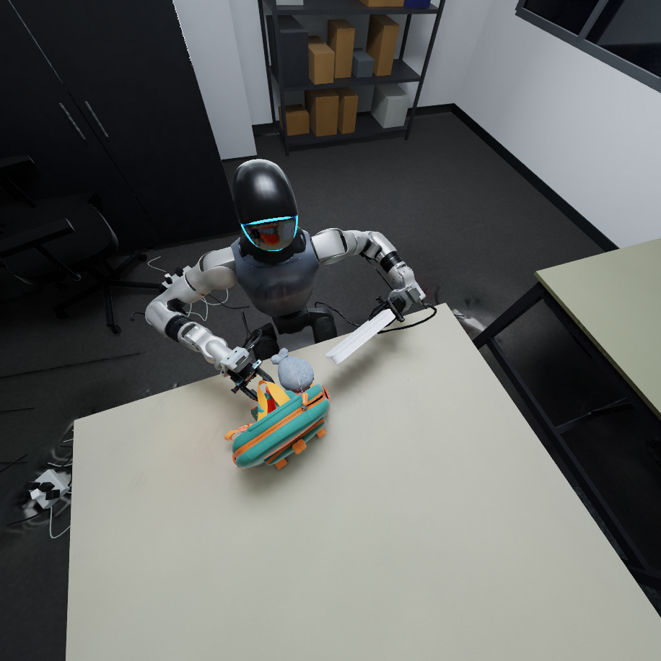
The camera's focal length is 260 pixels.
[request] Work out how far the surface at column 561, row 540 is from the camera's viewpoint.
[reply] 62.8 centimeters
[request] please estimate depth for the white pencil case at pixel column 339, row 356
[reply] 62.9 centimeters
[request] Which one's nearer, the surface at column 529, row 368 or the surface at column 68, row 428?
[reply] the surface at column 68, row 428
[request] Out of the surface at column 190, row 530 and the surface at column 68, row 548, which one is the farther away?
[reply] the surface at column 68, row 548
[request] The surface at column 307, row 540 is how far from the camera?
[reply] 61.2 centimeters
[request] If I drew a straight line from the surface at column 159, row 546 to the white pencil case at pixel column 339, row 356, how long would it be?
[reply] 59.0 centimeters
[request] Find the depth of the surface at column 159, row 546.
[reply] 59.8 centimeters
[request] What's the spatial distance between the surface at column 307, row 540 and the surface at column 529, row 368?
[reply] 177.6 centimeters
